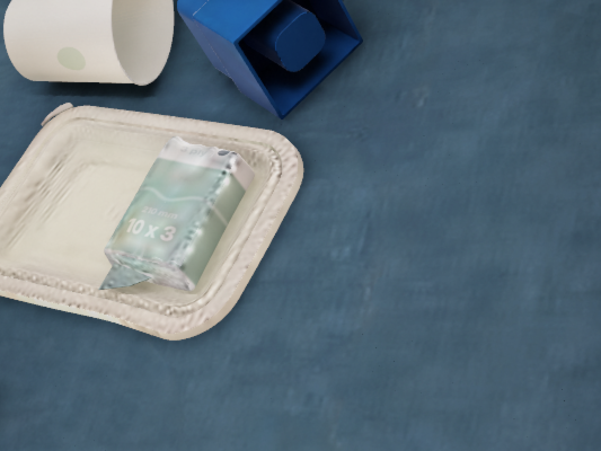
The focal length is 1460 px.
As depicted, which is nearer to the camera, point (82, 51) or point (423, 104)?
point (423, 104)

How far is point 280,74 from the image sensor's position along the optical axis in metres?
0.78

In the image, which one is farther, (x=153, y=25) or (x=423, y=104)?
(x=153, y=25)

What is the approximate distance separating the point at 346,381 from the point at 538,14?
221mm

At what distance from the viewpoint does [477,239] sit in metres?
0.67

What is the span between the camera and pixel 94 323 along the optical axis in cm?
73.5

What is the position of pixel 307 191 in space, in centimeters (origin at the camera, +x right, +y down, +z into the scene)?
(0.3, -1.7, 73.0)

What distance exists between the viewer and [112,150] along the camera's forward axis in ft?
2.63

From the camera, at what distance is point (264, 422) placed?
0.66m

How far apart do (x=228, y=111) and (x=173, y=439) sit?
0.652 ft

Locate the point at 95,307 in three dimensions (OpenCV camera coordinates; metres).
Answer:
(-0.103, 0.041, 0.733)

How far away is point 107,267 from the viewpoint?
0.75 meters

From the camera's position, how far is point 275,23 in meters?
0.74

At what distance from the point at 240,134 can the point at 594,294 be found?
0.723 ft

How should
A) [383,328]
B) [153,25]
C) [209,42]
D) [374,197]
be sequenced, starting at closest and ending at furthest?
1. [383,328]
2. [374,197]
3. [209,42]
4. [153,25]

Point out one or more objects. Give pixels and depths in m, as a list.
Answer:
- green tissue packet (184, 218): 0.719 m

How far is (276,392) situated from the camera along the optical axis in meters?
0.67
